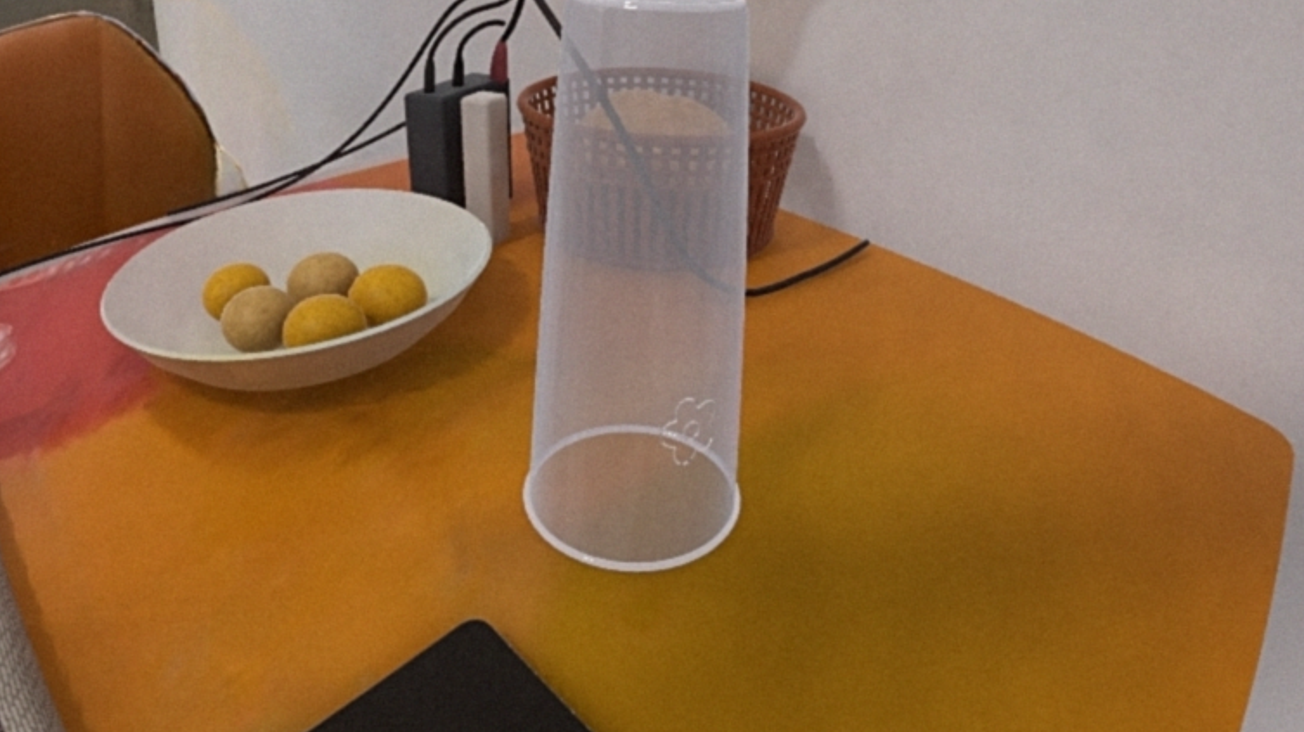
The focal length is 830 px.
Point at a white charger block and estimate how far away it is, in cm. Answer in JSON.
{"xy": [480, 115], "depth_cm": 43.2}
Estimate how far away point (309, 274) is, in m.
0.380
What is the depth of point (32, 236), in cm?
64.2
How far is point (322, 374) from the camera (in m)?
0.337
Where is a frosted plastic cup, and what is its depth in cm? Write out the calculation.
Location: (596, 433)
Endpoints: (542, 274), (744, 279)
Apparent span = sqrt((744 - 542)**2 + (279 - 274)**2) = 202 px
Actual span ~ 5.9 cm
Depth = focal length * actual span / apparent span = 830 * 5.9 / 202 = 24.2 cm
